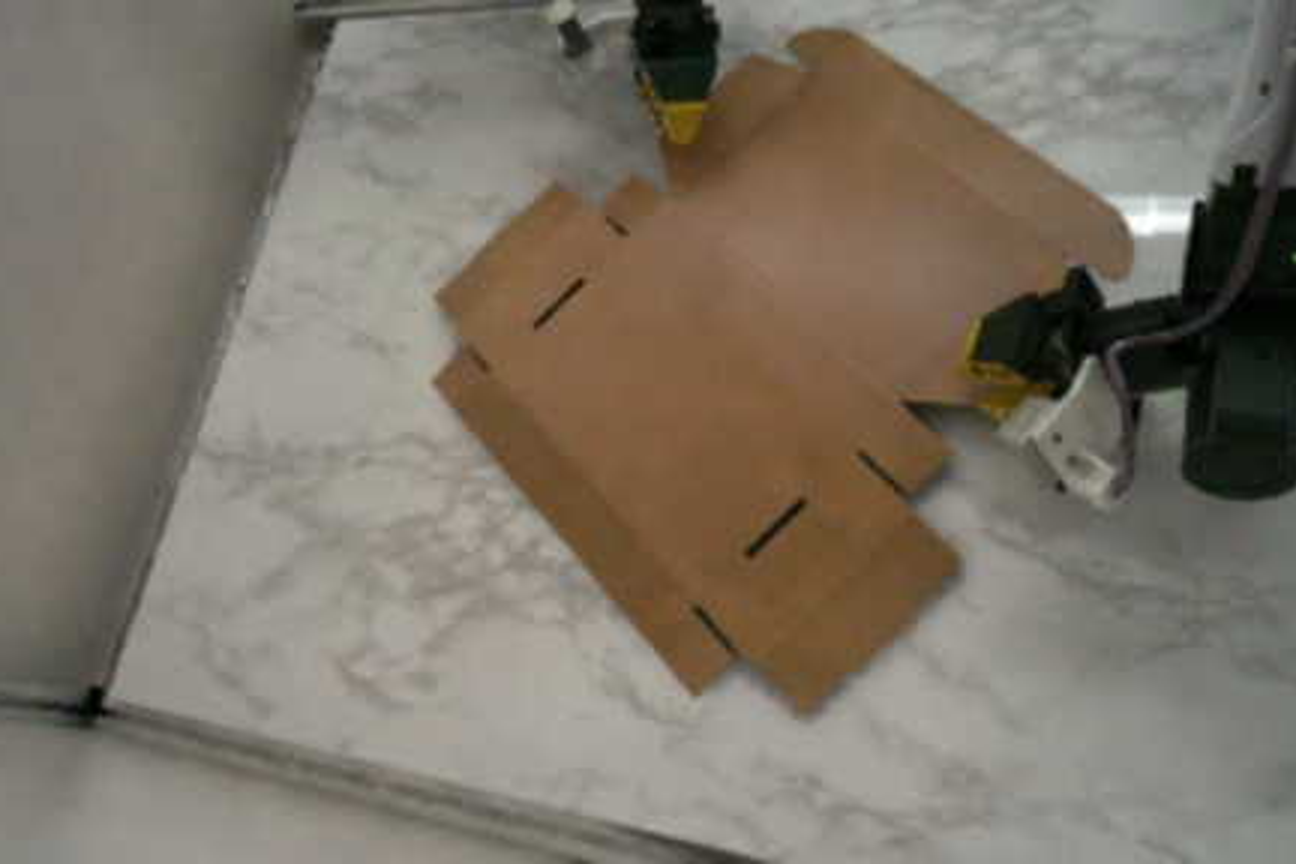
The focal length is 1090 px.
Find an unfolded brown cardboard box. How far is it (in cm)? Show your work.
Pixel: (889, 259)
Opposite edges: (576, 554), (1001, 129)
Size in the image = sqrt((1001 - 576)^2 + (554 - 129)^2) = 601 px
Actual size: about 46.2 cm
Depth = focal length * actual size / size in the image = 1090 * 46.2 / 601 = 83.8 cm
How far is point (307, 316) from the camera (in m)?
1.020
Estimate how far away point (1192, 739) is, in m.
0.663
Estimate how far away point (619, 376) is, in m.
0.867
